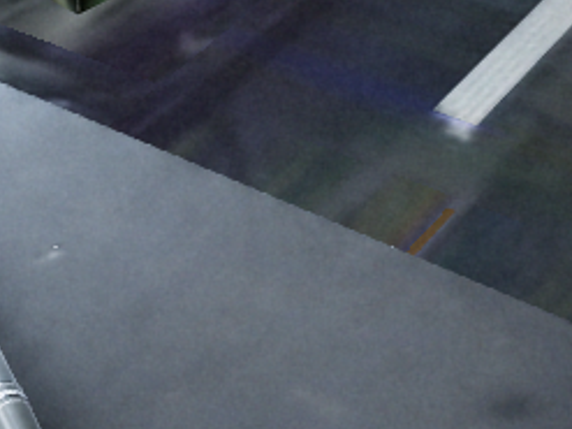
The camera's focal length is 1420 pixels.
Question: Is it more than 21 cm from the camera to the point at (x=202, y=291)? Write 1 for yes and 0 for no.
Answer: 1

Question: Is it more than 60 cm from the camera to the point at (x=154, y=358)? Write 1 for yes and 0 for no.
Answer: 0

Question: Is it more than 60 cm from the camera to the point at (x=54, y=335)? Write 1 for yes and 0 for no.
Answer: 0

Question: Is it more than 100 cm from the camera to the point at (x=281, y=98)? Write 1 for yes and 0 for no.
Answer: 1

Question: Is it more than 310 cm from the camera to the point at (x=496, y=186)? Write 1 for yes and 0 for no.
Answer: 0

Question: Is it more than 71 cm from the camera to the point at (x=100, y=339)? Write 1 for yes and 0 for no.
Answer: 0

